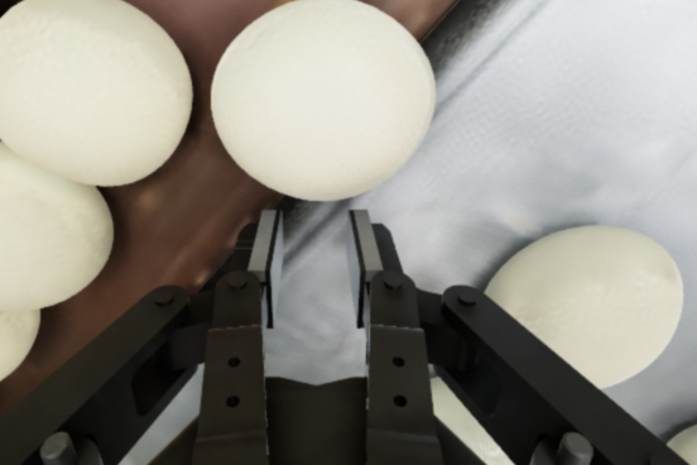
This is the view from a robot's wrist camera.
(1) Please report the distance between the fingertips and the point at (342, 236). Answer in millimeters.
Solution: 18 millimeters
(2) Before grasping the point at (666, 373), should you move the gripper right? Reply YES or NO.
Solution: YES
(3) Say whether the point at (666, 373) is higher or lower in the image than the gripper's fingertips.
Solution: lower
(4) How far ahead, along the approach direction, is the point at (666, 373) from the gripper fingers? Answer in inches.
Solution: 0.6 inches
